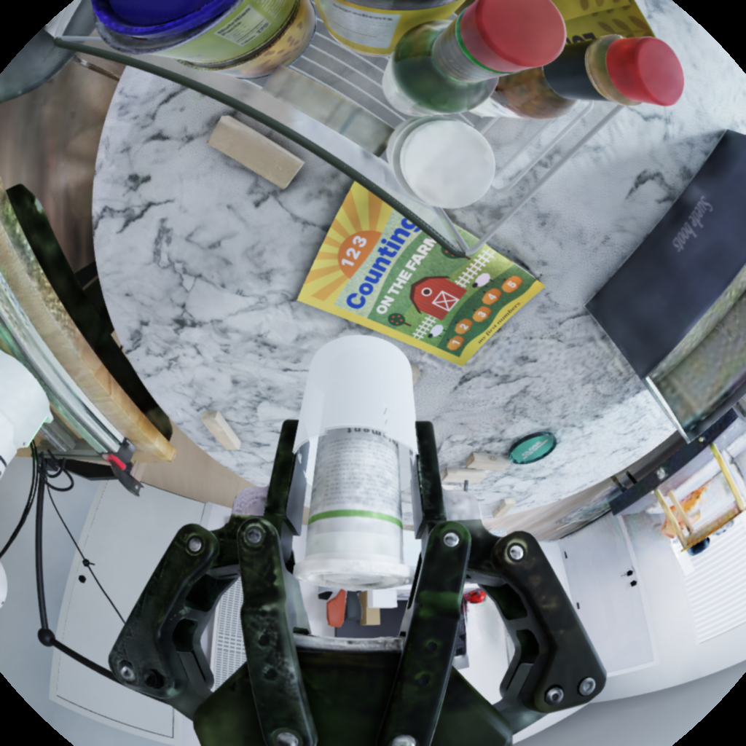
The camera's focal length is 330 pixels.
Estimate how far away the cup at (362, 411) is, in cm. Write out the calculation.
Real span ≈ 3.9 cm
Edges: (300, 408), (415, 414)
Span in pixels = √((415 − 300)² + (414 − 408)²) = 115 px
Depth = focal length × real span ÷ span in pixels = 330 × 3.9 ÷ 115 = 11.2 cm
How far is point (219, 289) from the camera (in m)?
0.288
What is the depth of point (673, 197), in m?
0.204
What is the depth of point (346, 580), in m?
0.082
